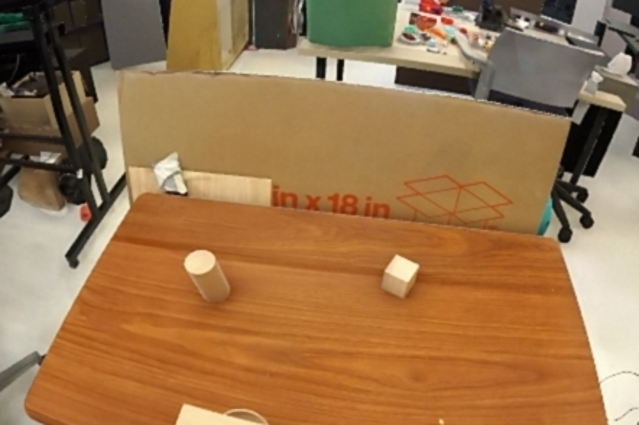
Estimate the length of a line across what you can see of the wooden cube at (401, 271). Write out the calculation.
True size ≈ 4.0 cm
Edges: (391, 293), (407, 260)
Size in pixels = √((407 - 391)² + (293 - 260)²) = 37 px
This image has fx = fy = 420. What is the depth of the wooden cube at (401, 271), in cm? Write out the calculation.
Depth = focal length · true size / size in pixels = 420 · 4.0 / 37 = 45.4 cm
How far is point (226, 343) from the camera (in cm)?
39.6
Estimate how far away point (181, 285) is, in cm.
44.6
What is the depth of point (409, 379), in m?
0.372
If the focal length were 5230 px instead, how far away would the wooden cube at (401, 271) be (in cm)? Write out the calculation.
Depth = focal length · true size / size in pixels = 5230 · 4.0 / 37 = 565.4 cm
